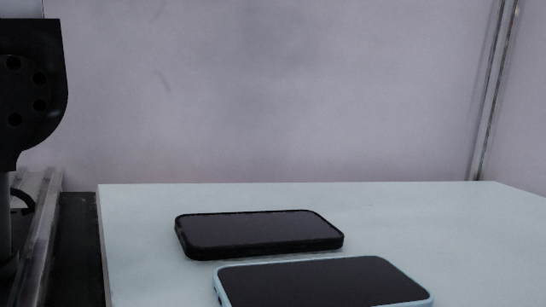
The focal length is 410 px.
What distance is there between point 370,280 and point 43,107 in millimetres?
246

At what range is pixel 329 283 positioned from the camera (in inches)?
11.69

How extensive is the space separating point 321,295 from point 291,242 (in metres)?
0.084

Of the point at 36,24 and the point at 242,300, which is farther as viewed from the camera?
the point at 242,300

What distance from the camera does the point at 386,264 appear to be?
13.27 inches

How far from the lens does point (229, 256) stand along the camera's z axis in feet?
1.110

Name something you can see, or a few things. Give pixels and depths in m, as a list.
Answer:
- black phone (241, 225): 0.385 m

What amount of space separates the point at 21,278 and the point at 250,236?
17.3 cm

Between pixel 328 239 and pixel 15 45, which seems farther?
pixel 328 239

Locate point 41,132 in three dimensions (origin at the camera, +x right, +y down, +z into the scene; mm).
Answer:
(-126, -11, 224)

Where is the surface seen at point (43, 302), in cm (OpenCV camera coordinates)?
(-15.9, 10.3, 28.6)

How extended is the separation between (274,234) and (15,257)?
0.202 metres

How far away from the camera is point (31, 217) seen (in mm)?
313

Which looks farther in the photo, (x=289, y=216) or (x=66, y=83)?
(x=289, y=216)

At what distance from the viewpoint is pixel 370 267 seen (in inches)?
12.97

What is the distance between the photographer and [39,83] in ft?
0.709

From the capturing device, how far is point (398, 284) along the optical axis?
306 mm

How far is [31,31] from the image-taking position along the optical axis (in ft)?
0.682
